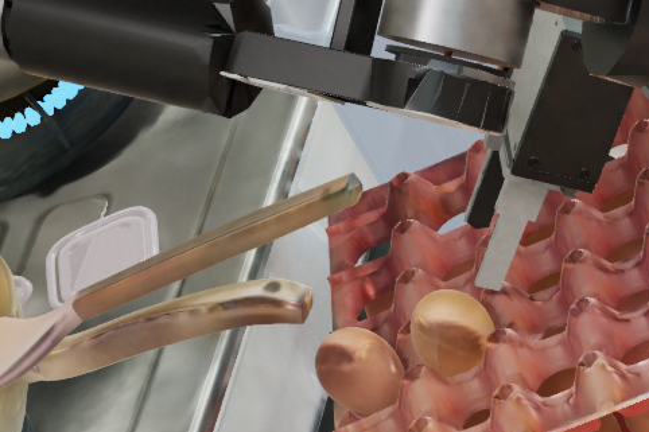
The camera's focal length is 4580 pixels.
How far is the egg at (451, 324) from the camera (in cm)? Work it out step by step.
Actual span ≈ 4.3 cm
Opposite edges: (435, 370), (463, 293)
Span in pixels = √((463 − 435)² + (370 − 293)²) = 82 px
Distance = focal length × actual span / span in pixels = 4580 × 4.3 / 82 = 240.2 cm
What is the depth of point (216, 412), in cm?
252.9
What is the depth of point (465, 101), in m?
1.812
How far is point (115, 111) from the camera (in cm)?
282.0
